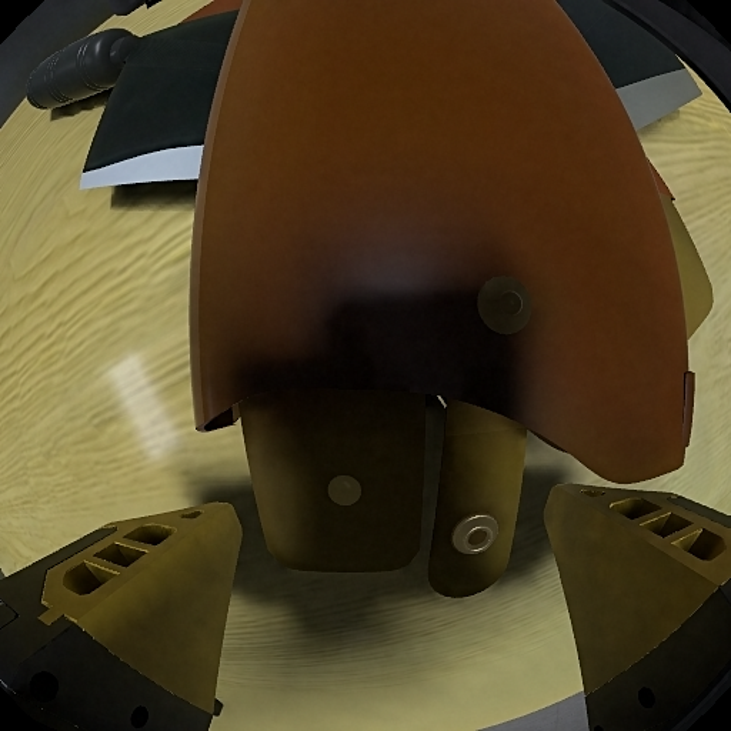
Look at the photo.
Question: Distance between the brown leather blade guard at pixel (x=473, y=139) and point (x=380, y=380) please
(in centimeters)
Answer: 5.3 cm.

Question: Along the viewing direction, how far away is the brown leather blade guard at pixel (x=473, y=139), in centimeters?
Answer: 5.5 cm.

Question: Depth reading at point (x=380, y=380), in centimeters?
Answer: 5.6 cm.

Question: How far back from the lens is point (x=86, y=356), in centimeters?
Answer: 11.7 cm.

Question: Distance between point (x=207, y=531) and point (x=430, y=600) please
(in centimeters)
Answer: 10.2 cm.

Question: Am I right that point (x=149, y=451) is closer to the camera than point (x=207, y=531), or not? (Y/N)
Answer: N.

Question: Measure point (x=142, y=381) to point (x=149, y=451), straight line. (in centimeters)
Answer: 3.0 cm.

Question: I want to know how far point (x=142, y=381) is from the camera. (in centimeters)
Answer: 11.6 cm.

